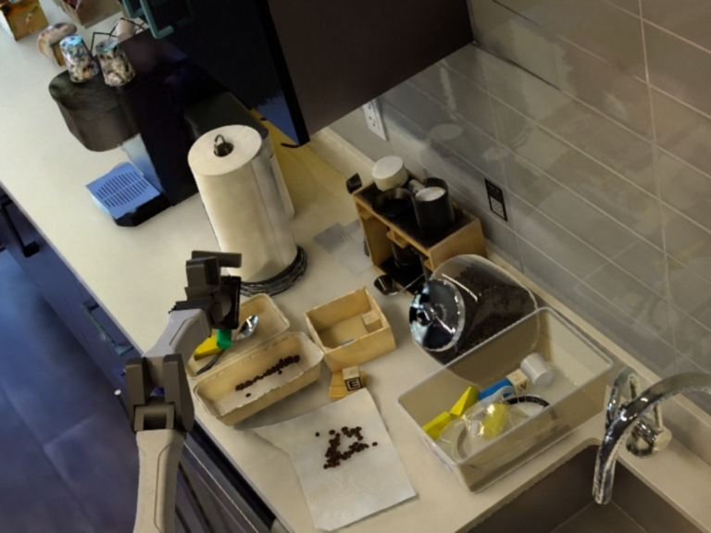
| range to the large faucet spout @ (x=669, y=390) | 1.86 m |
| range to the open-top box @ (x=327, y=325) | 2.65 m |
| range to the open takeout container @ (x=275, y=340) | 2.61 m |
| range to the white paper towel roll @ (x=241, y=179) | 2.58 m |
